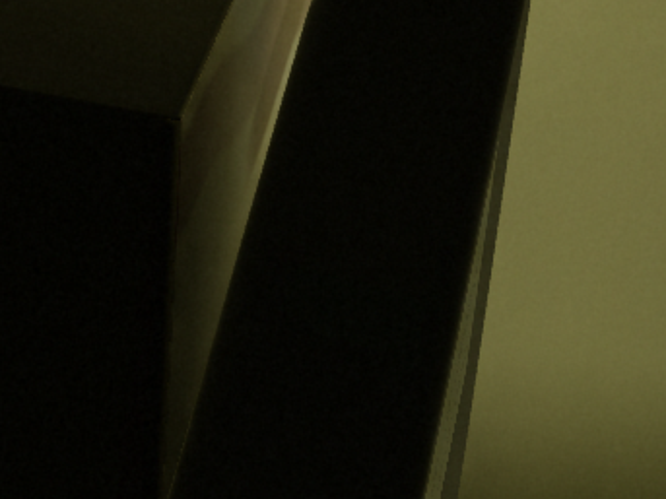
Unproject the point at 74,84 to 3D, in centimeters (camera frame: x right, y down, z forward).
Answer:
(-3.8, -2.4, 47.9)

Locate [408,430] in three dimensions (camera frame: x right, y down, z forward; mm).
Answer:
(10, 24, 433)

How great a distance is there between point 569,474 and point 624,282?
59 millimetres

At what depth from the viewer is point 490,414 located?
0.652 metres

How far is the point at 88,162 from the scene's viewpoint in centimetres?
48.3

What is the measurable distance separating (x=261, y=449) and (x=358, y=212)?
0.050m

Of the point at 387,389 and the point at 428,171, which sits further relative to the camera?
the point at 428,171

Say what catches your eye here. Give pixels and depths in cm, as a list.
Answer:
- black rounded slab (385,208): 46.5 cm

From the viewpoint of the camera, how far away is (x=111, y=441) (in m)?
0.521

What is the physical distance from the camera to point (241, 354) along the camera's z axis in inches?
17.37

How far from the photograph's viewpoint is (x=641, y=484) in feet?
2.101

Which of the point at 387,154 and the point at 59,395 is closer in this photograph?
the point at 387,154

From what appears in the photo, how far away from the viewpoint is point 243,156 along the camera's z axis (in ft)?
1.806

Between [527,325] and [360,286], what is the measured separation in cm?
22.2

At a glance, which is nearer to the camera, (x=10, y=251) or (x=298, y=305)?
(x=298, y=305)

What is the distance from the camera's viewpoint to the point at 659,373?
664 mm

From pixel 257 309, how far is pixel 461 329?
0.119ft

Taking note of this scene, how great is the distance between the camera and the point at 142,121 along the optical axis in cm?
47.5
